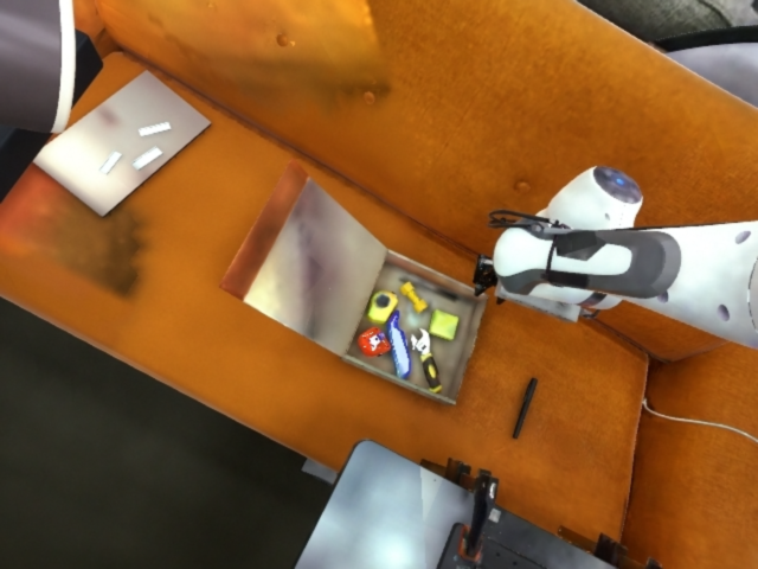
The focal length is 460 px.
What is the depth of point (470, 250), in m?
1.030
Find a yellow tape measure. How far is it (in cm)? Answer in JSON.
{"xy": [380, 315], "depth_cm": 93.9}
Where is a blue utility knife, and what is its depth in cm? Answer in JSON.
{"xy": [392, 324], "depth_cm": 94.7}
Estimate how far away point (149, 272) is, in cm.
89.2
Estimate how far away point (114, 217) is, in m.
0.908
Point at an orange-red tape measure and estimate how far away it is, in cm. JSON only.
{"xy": [372, 339], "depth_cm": 90.8}
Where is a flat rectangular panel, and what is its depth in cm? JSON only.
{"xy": [92, 141], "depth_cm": 92.5}
